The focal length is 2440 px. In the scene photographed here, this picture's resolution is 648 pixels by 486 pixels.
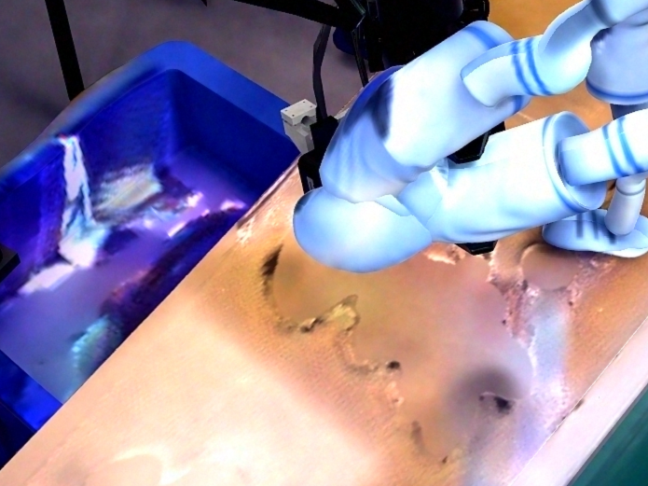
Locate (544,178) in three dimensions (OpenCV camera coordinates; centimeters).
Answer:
(13.2, -3.8, 145.6)

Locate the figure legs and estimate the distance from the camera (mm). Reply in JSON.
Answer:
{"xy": [400, 208], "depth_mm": 1452}

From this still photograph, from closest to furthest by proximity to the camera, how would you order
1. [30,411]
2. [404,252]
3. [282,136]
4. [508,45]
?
1. [508,45]
2. [404,252]
3. [30,411]
4. [282,136]

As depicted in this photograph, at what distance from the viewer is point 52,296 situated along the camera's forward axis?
2247mm

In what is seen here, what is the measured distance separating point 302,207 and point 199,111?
825 mm

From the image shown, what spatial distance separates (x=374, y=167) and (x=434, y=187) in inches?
2.01

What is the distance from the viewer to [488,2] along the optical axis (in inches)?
65.13

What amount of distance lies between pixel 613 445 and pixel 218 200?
2.196 ft

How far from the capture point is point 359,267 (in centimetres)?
147.5

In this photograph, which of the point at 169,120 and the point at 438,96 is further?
the point at 169,120

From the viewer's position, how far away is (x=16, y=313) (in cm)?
223.9

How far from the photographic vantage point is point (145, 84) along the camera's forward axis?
89.07 inches

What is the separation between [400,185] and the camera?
1443 mm

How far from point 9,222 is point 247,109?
0.24 metres

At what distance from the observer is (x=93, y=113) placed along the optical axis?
224.3cm

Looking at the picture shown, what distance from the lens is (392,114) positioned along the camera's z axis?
4.630ft

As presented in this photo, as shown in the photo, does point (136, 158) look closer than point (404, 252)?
No

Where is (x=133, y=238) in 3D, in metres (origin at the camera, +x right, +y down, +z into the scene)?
(-0.177, -0.004, 2.279)
